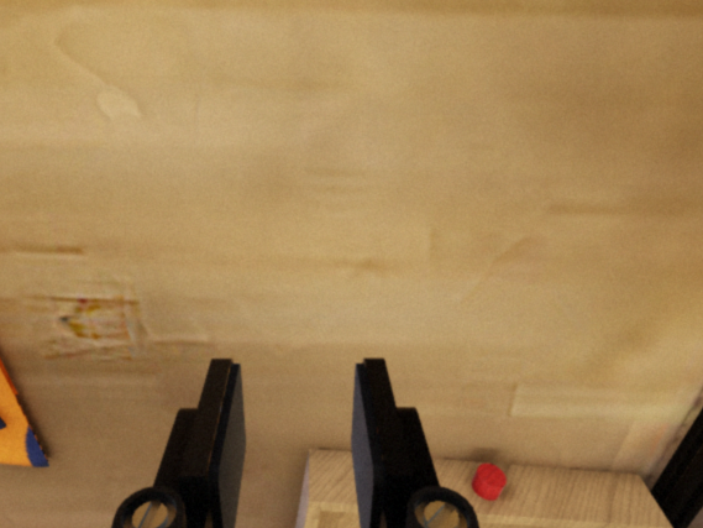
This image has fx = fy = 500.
Which one is less deep in the scene, the spot at (248,313) or the spot at (126,433)?
The spot at (248,313).
Which one is less deep in the scene, the spot at (16,442) or the spot at (400,474)?
The spot at (400,474).
I'd like the distance from the camera to the spot at (482,291). [mm]
272 mm.
If I drew a straight line from the spot at (482,291) to the spot at (16,442), how long would it be, in mm?
299 mm.
How far are the spot at (126,433) and the spot at (248,313) from each other, in mm?
130 mm.
Camera distance of the spot at (583,353), in mm?
299 mm.
